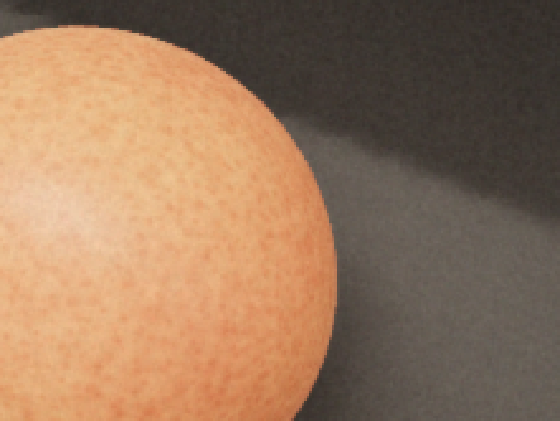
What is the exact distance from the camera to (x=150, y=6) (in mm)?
283

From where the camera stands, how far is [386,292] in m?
0.26

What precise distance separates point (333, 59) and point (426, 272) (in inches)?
1.81

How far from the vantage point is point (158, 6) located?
283mm

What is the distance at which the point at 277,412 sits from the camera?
0.692 ft

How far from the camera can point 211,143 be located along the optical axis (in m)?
0.20

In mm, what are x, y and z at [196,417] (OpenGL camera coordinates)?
(-11, -28, -199)

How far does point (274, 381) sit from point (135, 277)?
1.13 inches

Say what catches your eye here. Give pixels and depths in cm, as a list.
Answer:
- orange (31,320): 18.9 cm

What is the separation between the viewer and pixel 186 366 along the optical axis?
0.638 feet

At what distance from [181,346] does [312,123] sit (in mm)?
90

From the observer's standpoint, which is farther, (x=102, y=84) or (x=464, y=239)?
(x=464, y=239)

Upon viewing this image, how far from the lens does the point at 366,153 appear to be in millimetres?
272

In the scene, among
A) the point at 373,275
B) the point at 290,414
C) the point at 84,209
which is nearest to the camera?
the point at 84,209

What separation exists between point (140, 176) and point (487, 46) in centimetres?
10.5

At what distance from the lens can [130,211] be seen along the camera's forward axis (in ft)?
0.63

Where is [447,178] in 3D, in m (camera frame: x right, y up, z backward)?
(0.032, 0.006, -0.270)

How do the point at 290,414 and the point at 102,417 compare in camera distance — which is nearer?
the point at 102,417
